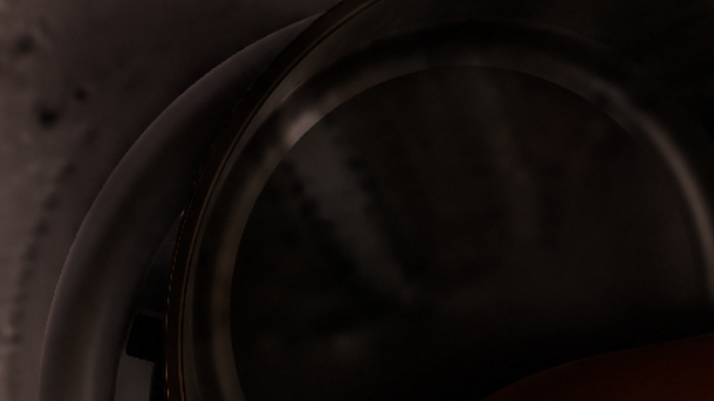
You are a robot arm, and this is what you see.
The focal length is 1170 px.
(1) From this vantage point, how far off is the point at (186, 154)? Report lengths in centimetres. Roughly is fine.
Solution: about 17 centimetres
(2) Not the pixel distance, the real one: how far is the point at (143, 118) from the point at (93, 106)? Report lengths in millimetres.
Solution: about 8 millimetres
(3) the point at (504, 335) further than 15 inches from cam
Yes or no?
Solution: no
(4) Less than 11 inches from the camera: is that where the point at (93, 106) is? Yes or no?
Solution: yes
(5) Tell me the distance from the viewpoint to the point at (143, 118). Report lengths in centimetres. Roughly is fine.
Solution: about 18 centimetres
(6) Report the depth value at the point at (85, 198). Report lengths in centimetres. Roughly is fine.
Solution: about 18 centimetres
